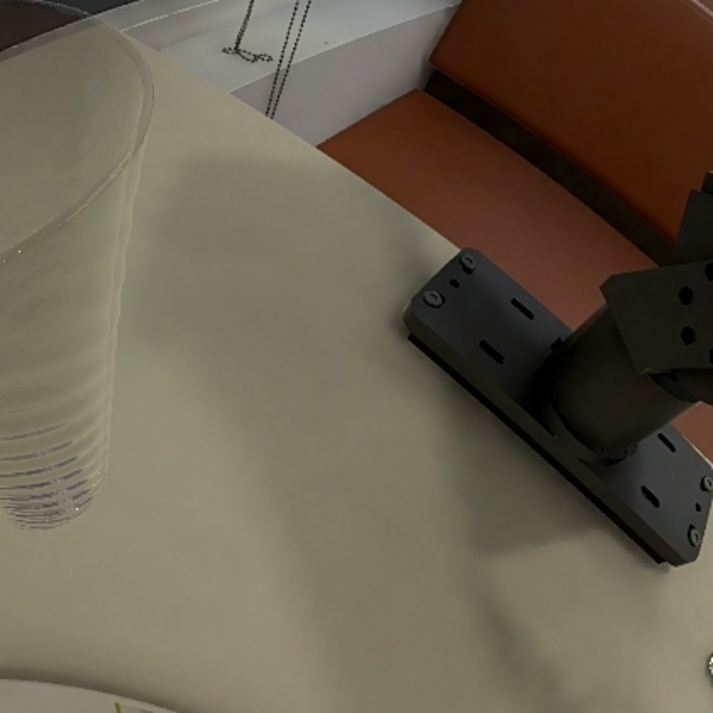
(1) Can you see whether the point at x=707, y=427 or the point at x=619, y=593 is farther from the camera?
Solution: point at x=707, y=427
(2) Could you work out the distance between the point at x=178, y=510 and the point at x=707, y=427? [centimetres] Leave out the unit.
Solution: 91.3
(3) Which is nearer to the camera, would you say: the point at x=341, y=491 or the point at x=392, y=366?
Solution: point at x=341, y=491
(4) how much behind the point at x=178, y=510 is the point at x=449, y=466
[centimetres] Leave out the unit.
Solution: 4.8
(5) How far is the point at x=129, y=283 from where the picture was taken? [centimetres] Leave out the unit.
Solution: 22.8
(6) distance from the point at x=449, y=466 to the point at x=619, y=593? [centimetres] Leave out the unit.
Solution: 10.9
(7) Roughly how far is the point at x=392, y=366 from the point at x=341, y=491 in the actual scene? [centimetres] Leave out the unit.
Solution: 6.7
